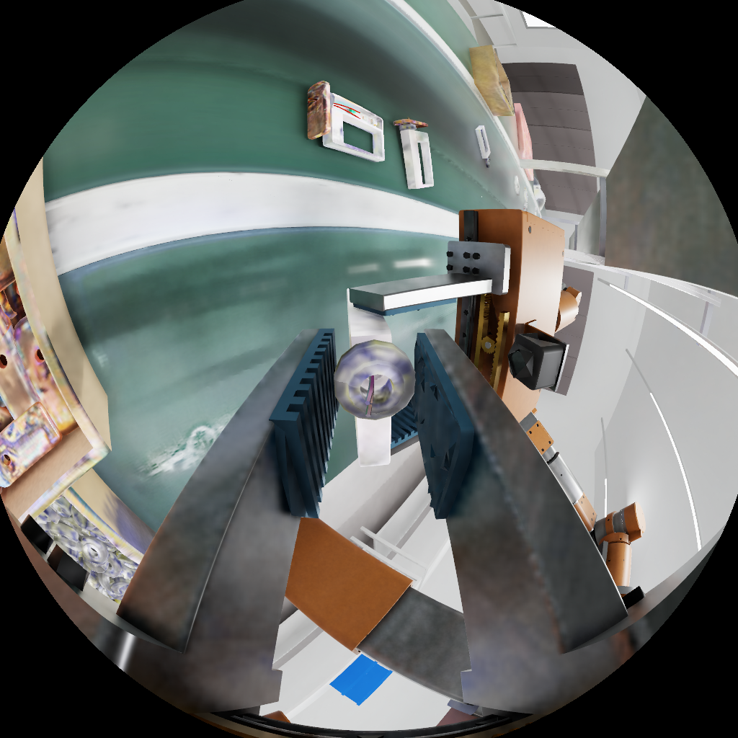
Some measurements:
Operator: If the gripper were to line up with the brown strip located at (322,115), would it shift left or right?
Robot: left
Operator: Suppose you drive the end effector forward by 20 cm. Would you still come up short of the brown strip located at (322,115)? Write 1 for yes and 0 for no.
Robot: 0
